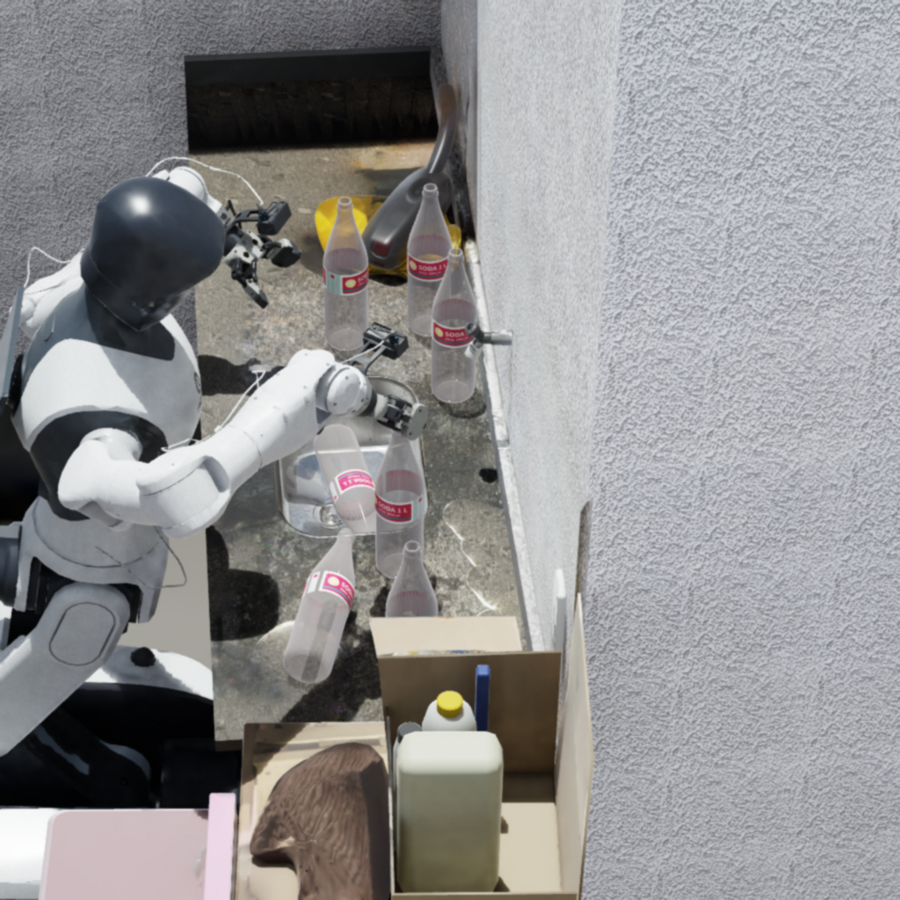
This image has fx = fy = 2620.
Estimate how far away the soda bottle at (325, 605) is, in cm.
440.2
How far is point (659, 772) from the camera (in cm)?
412.9
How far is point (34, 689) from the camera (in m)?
4.611
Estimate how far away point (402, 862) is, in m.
3.823
